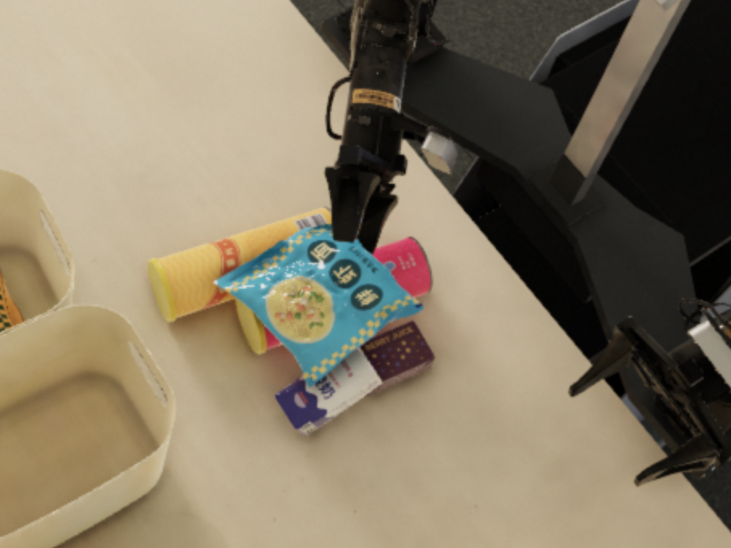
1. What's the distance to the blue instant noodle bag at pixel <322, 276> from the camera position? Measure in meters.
The camera sees the blue instant noodle bag at pixel <322, 276> at a depth of 1.35 m.
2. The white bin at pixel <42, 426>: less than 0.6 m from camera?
no
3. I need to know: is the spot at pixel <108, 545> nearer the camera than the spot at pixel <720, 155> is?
yes
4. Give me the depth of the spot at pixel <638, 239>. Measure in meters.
The spot at pixel <638, 239> is at a depth of 1.55 m.
